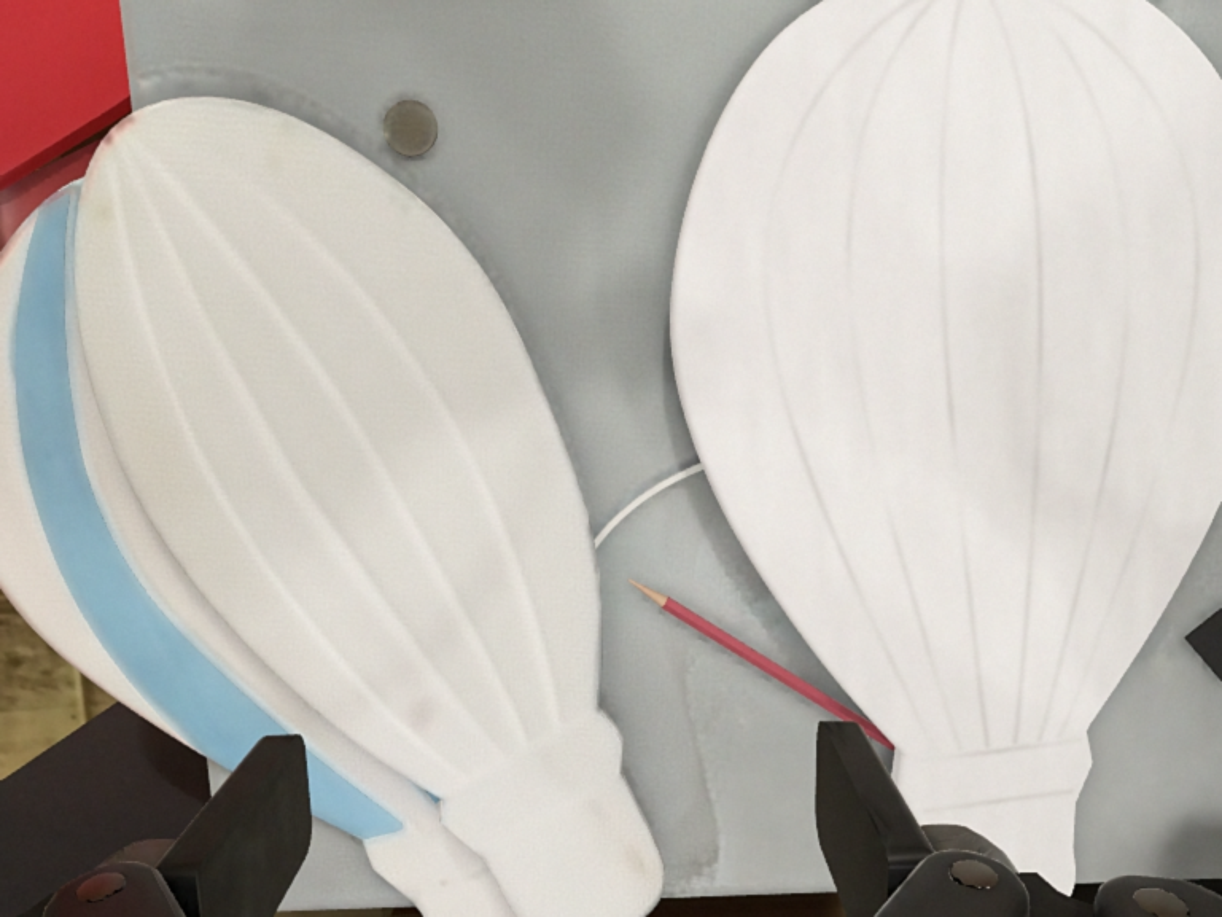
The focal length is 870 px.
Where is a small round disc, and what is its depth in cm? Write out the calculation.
Position in the image: (411, 121)
Edges: (410, 100), (410, 155)
Size in pixels = 155 - 100 = 55 px
Physical size ≈ 2.2 cm
Depth = focal length * physical size / size in pixels = 870 * 2.2 / 55 = 34.8 cm
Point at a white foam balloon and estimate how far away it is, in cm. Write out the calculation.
Position in the image: (307, 300)
Edges: (210, 604), (559, 429)
Size in pixels = sqrt((559 - 210)^2 + (604 - 429)^2) = 390 px
Physical size ≈ 16.3 cm
Depth = focal length * physical size / size in pixels = 870 * 16.3 / 390 = 36.4 cm
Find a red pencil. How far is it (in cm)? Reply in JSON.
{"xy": [691, 618], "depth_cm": 37.5}
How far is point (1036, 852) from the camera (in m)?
0.379
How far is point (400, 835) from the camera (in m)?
0.380
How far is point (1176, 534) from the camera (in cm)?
36.4
